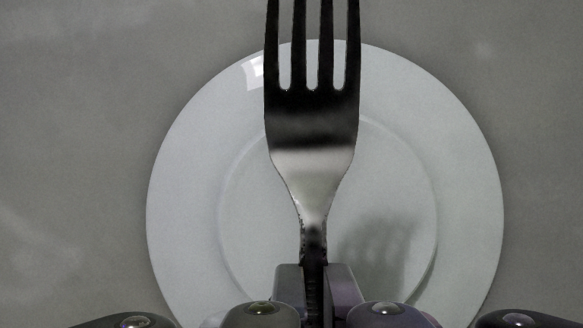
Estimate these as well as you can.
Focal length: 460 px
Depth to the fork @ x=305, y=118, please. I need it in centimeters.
11.8
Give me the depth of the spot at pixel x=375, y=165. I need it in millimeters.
165
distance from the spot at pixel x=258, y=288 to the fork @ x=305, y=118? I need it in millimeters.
75
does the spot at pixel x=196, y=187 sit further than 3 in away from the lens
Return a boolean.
true
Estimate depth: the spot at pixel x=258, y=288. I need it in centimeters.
16.5
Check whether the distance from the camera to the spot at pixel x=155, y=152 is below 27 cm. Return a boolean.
true
